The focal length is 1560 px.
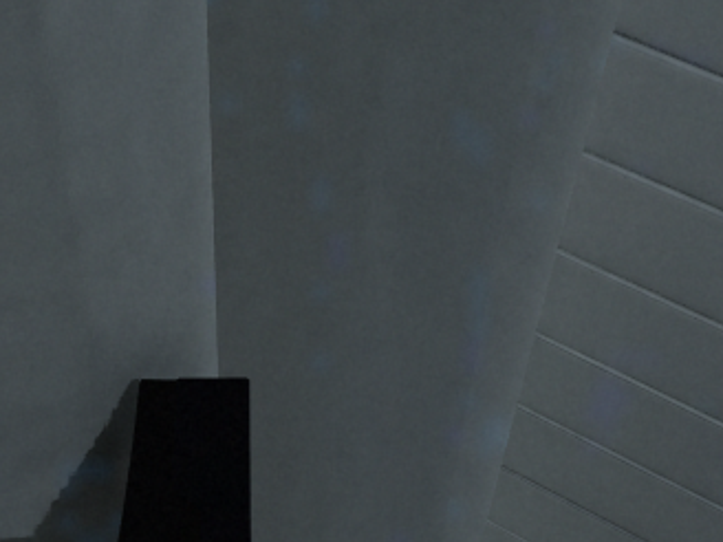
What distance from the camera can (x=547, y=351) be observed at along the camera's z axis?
2.670 ft

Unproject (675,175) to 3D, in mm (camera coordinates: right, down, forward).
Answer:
(131, -40, 665)

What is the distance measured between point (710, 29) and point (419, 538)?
0.823ft

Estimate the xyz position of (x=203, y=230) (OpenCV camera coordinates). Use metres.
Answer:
(-0.015, -0.004, 0.153)

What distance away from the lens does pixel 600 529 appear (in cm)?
92.0

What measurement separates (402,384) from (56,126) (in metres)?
0.261

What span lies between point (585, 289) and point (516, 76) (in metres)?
0.479

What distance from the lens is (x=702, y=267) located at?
0.699m

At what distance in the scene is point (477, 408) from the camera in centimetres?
39.1

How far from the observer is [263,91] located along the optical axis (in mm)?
299

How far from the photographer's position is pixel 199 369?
16.9 cm

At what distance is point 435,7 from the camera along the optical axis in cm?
27.1

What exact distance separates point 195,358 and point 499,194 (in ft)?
0.525

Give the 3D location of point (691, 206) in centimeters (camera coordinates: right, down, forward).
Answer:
(14.0, -2.8, 67.4)

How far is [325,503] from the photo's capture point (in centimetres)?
43.0

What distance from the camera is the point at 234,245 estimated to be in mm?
344

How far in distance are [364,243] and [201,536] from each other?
20.1 cm

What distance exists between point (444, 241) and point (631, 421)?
0.513 m
